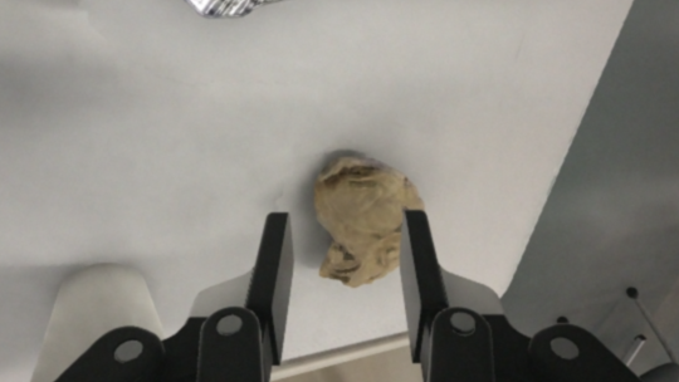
[request] What is the distance between the camera and the crumpled beige paper at (374, 224)?
A) 10.1 cm B) 16.6 cm C) 27.4 cm D) 6.1 cm
[reply] C
[request] Checking: how far is the spot at (411, 282) from my camera right now?
A) 11.4 cm B) 17.1 cm C) 7.6 cm D) 25.6 cm
[reply] A
[request] Distance of the crumpled beige paper at (374, 224) relative to the spot at (81, 365)?
A) 9.6 cm B) 29.0 cm C) 20.1 cm D) 13.9 cm
[reply] C
[request] Taking 70 cm as the threshold, is the spot at (585, 120) beyond it from the camera?
A) No B) Yes
[reply] B
[request] Tell me the distance between the camera and the spot at (81, 365).
A) 8.5 cm B) 4.0 cm
[reply] A
[request] How much distance lies between the spot at (675, 9) and the spot at (585, 120), point to point?
A) 28.5 cm B) 95.5 cm C) 42.6 cm D) 63.8 cm
[reply] C
